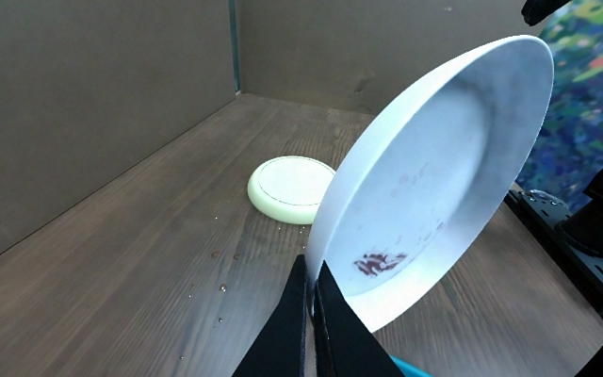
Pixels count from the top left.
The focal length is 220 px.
Along the camera's viewing axis, the white plate near (436, 167) is 0.130 metres out.
Measured from the camera, the closer of pixel (159, 11) and pixel (390, 344) is pixel (390, 344).
Of pixel (96, 320) and pixel (163, 204), the one nearer the lens is pixel (96, 320).
Looking through the camera, pixel (554, 376) is about 0.219 metres away.
Pixel (110, 161) is at a depth of 0.363 metres.
The range from the camera to pixel (494, 359) is 0.225 metres.
